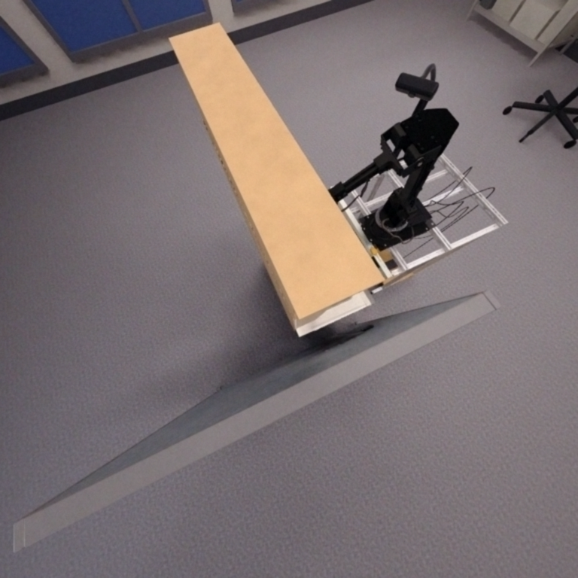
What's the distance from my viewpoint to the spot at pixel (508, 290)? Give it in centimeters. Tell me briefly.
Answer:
That's 126 centimeters.
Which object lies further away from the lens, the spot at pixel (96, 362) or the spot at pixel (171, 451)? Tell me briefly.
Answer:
Probably the spot at pixel (96, 362).
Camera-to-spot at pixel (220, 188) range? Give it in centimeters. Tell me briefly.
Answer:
I'd say 161 centimeters.
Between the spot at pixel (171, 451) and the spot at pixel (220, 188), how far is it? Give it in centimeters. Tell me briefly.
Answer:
Straight line: 181 centimeters.
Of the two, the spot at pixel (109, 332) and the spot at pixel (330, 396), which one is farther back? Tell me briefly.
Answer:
Looks like the spot at pixel (109, 332).
